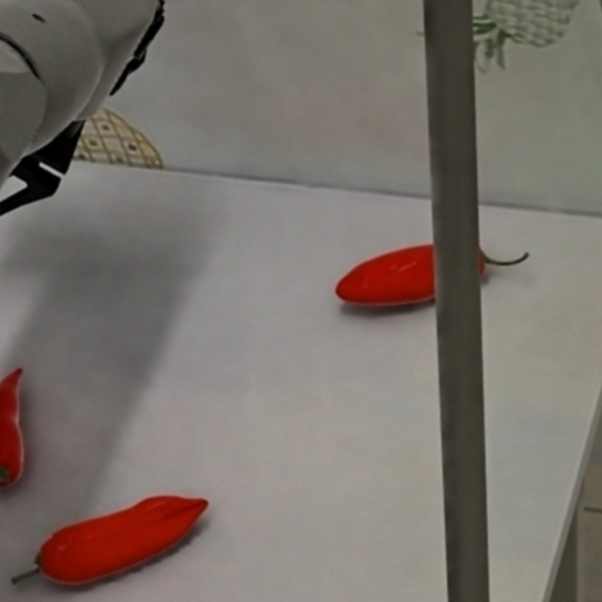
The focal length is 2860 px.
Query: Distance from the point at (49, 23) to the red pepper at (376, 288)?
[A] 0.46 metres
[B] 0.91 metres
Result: A
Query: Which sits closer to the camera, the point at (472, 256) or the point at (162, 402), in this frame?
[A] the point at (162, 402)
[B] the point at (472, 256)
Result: B
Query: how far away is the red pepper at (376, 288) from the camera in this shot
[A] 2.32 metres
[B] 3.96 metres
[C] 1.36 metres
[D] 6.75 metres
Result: A
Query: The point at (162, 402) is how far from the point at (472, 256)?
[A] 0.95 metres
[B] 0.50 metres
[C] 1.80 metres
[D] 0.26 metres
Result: A
